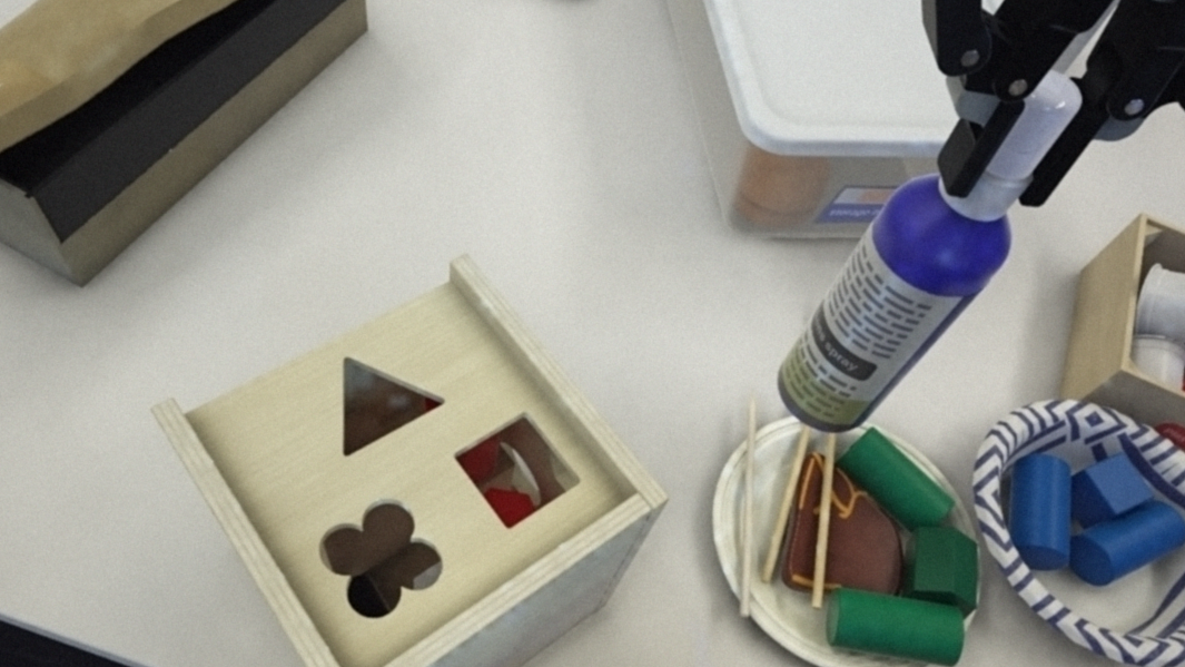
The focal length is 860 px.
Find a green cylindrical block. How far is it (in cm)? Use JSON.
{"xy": [937, 634], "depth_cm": 40.2}
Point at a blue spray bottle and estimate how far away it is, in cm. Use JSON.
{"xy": [869, 327], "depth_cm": 34.1}
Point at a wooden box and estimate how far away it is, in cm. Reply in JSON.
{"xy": [509, 630], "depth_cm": 31.4}
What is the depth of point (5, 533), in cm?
40.8
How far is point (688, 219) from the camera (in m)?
0.56
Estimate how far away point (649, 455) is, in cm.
47.5
